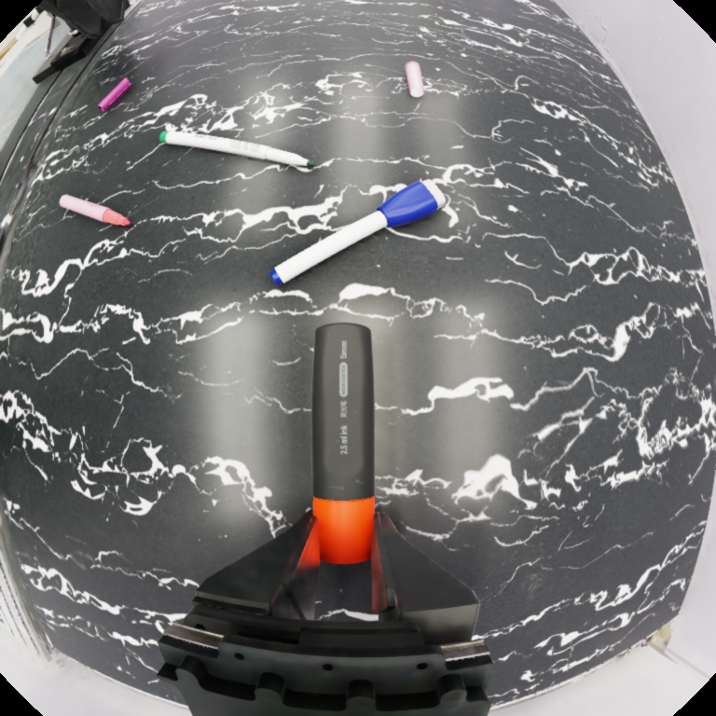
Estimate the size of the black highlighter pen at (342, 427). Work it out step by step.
Real size ≈ 7.4 cm
Edge pixels: (342, 322), (343, 501)
Size in the image = sqrt((343 - 342)^2 + (501 - 322)^2) = 179 px
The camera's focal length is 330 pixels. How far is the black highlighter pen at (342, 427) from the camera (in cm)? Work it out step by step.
Distance = focal length * real size / size in the image = 330 * 7.4 / 179 = 13.6 cm
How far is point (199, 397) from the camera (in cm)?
17.3
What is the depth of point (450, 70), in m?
0.204
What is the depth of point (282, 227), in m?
0.184
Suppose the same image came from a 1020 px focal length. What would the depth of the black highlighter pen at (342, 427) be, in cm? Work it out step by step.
Distance = focal length * real size / size in the image = 1020 * 7.4 / 179 = 42.2 cm
